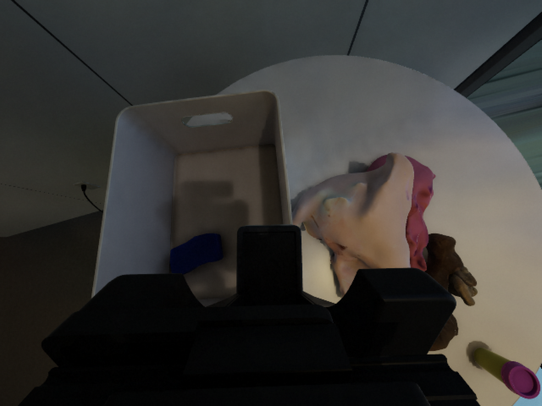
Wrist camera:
In a straight line, how far is the pale pink cloth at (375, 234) from the fingertips in m? 0.219 m
How far to the left or right of where the gripper is pointing is the blue sponge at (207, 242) in m? left by 0.130 m
I need to center on the dark brown figurine at (451, 280). Shift left or right? right
How far should I advance the hand so its fingertips are level with the dark brown figurine at (451, 280) in m? 0.124 m
